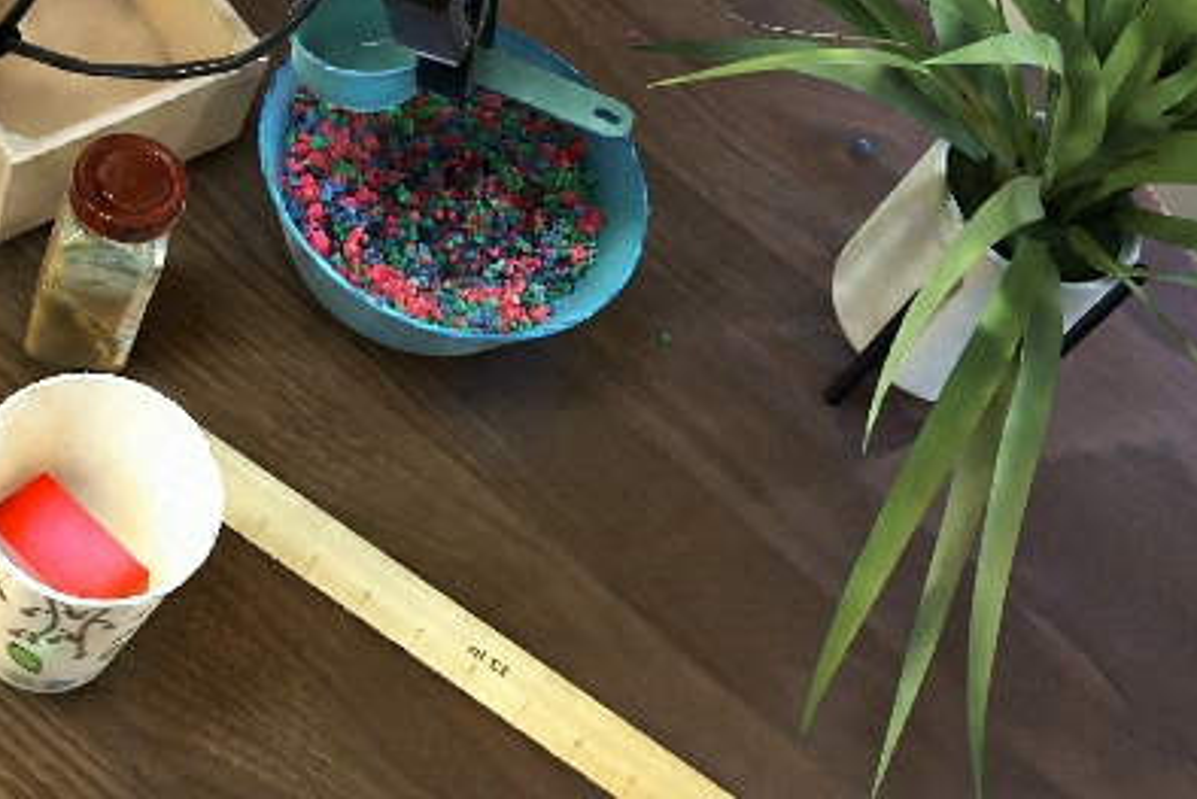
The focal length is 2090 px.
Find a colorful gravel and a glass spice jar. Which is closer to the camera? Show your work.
Colorful gravel: pixel (451, 129), depth ≈ 93.2 cm
Glass spice jar: pixel (107, 287), depth ≈ 81.3 cm
Depths: 81.3 < 93.2
Closer to the camera: glass spice jar
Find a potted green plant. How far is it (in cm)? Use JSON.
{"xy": [1125, 101], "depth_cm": 83.1}
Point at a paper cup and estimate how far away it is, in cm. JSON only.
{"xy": [174, 511], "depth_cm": 75.4}
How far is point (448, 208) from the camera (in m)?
0.928
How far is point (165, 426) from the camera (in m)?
0.739
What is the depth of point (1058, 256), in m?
0.881
